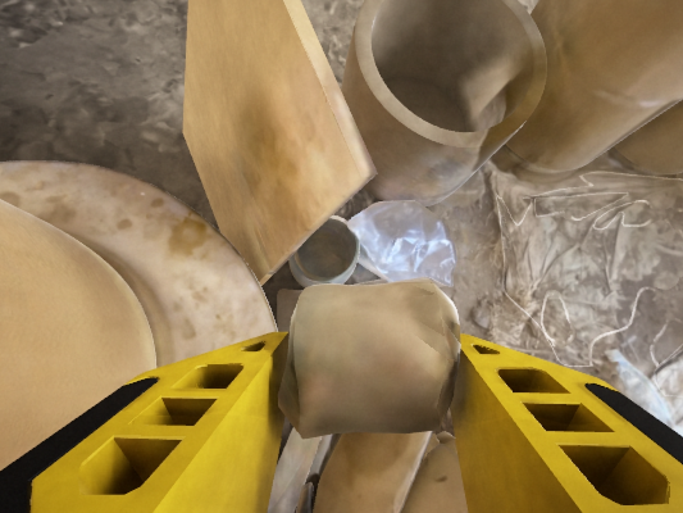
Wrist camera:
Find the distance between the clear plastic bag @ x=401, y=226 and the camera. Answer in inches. 17.7 in from the camera.
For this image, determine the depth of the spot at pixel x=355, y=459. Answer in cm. Its depth is about 42.2 cm.
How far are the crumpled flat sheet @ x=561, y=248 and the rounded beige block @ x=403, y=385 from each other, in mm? About 673 mm, straight-line.
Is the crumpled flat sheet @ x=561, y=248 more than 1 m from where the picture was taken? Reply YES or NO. NO
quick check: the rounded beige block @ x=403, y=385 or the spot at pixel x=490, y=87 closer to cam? The rounded beige block @ x=403, y=385, it seems.
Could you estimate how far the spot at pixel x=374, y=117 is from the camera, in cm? Approximately 39.4 cm.
